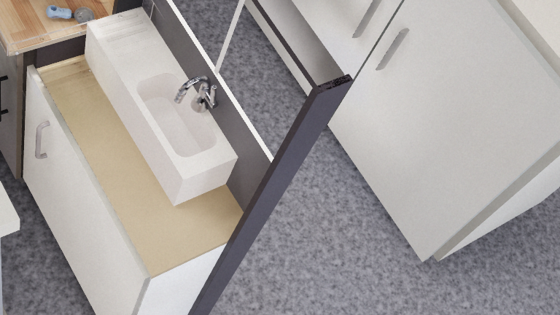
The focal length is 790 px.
1. I'd like to know the distance between the white cupboard at (x=87, y=222) and point (x=496, y=212). In metres, please. Reply in plain English.
Close to 0.90 m.
2. Find the distance between the white cupboard at (x=87, y=222) and the camera. In metres, please. Reply in plain English.
About 1.46 m from the camera.
3. Point (x=471, y=292) is how far from the camera (metres)? Reply in plain English.
Roughly 1.99 m from the viewpoint.
